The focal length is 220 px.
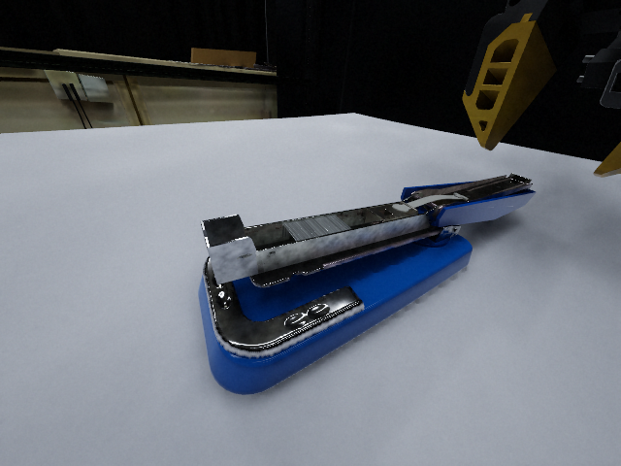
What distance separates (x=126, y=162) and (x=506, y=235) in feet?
1.065

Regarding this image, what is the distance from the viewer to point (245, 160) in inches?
9.24

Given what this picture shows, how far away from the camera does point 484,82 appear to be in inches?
5.29

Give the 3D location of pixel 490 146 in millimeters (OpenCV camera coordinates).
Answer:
(123, -59, 147)

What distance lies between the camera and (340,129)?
16.19 inches

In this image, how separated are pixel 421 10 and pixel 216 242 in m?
1.508

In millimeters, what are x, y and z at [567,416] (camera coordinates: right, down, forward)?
(78, 56, 66)

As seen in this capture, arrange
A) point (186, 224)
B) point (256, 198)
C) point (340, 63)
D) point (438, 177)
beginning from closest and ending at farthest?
1. point (186, 224)
2. point (256, 198)
3. point (438, 177)
4. point (340, 63)

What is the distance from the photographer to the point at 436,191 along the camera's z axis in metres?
0.124

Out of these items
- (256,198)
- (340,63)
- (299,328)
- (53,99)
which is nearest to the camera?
(299,328)

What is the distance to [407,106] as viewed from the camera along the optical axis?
1184mm

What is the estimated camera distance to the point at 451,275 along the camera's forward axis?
109 mm

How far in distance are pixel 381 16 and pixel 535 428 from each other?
1.610 meters

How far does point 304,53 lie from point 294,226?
63.46 inches

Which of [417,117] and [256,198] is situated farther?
[417,117]

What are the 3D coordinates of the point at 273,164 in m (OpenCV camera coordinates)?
(-0.040, -0.073, 0.230)

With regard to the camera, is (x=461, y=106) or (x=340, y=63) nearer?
(x=461, y=106)

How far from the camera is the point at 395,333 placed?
0.084 m

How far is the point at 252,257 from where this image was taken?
0.211ft

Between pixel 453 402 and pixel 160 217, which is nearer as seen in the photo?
pixel 453 402

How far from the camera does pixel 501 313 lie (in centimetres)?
9.5

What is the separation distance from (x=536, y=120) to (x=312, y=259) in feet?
4.550

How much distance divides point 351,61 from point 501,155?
1.343 m
